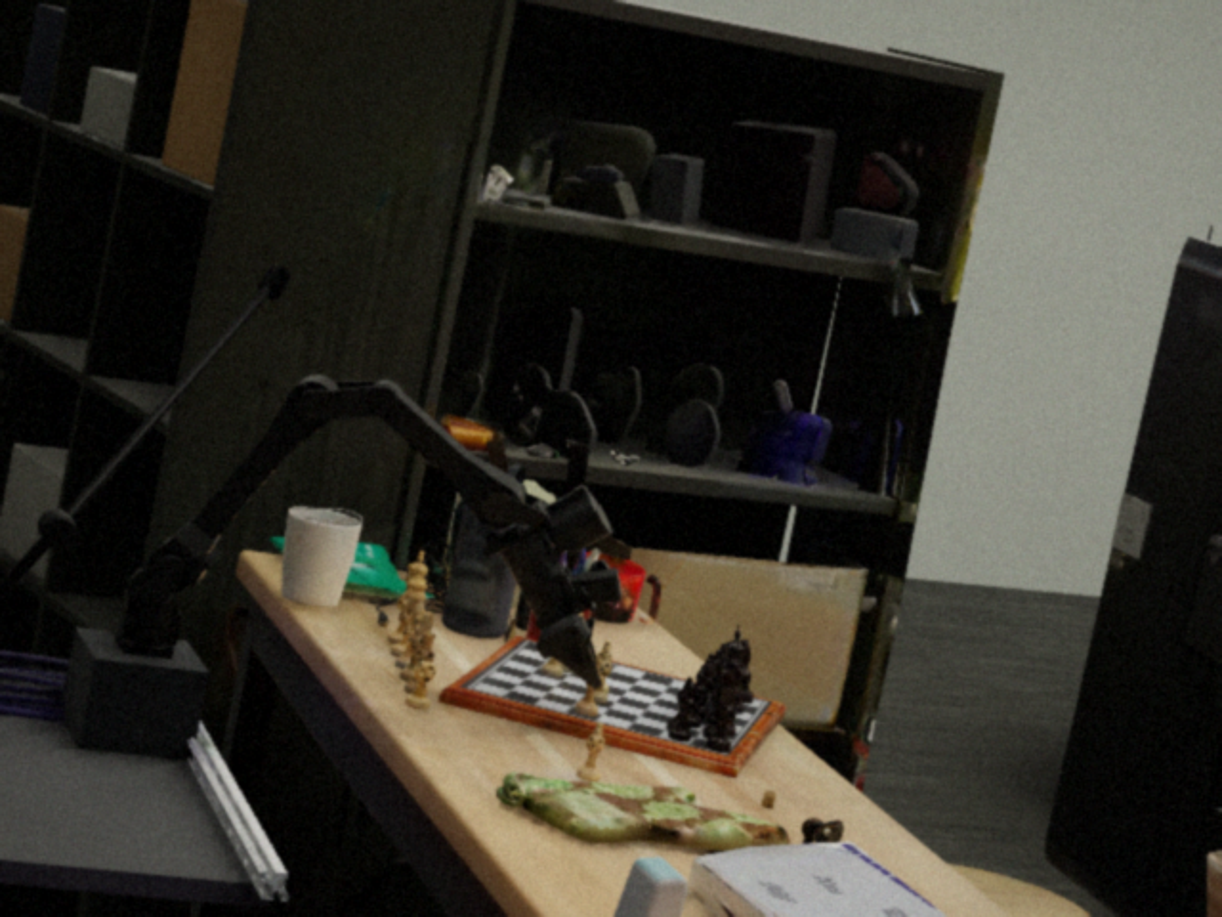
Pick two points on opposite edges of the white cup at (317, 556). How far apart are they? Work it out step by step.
Actual size ~ 9.2 cm
Edges: (282, 551), (351, 562)
Size in the image = sqrt((351 - 282)**2 + (562 - 551)**2) = 70 px
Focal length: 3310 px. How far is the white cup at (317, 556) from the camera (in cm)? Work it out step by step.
Depth = focal length * actual size / size in the image = 3310 * 9.2 / 70 = 435.0 cm
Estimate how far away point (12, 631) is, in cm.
556.4
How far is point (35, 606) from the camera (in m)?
5.57
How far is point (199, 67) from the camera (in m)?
4.93
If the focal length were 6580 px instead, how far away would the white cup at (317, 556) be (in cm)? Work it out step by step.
Depth = focal length * actual size / size in the image = 6580 * 9.2 / 70 = 864.8 cm
